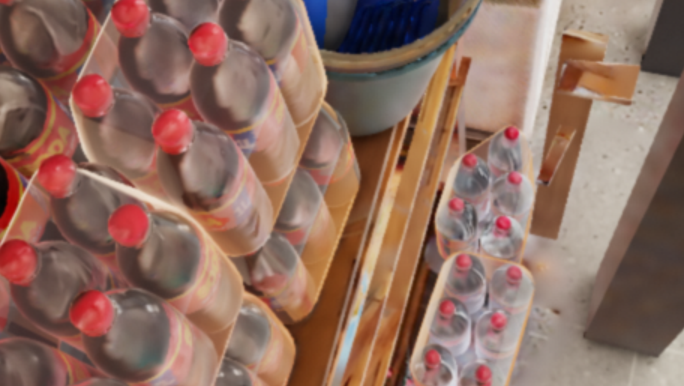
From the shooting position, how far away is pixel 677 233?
1222 millimetres

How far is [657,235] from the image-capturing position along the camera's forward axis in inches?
49.08

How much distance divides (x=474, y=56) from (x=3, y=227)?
1.212 meters

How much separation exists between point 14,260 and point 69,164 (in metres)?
0.080

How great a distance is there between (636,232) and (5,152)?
86.2 cm

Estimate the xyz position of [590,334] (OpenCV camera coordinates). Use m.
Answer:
(0.477, 0.271, 1.828)

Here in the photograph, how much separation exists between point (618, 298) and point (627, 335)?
233mm

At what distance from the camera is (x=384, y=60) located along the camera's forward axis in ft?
2.921

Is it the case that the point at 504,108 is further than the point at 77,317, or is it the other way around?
the point at 504,108

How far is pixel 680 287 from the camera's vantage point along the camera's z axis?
1.417 m

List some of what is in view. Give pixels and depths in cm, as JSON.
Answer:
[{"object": "cola pack", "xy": [125, 269], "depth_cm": 63.0}, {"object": "wrapped cola bottle packs", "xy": [231, 27], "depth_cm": 68.9}]

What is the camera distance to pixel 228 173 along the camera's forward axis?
2.349 feet

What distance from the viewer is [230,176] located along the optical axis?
718 millimetres

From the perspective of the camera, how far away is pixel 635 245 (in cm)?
130.7

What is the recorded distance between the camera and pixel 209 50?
682 millimetres

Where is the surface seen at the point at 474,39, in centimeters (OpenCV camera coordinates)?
(24.0, -27.9, 169.2)
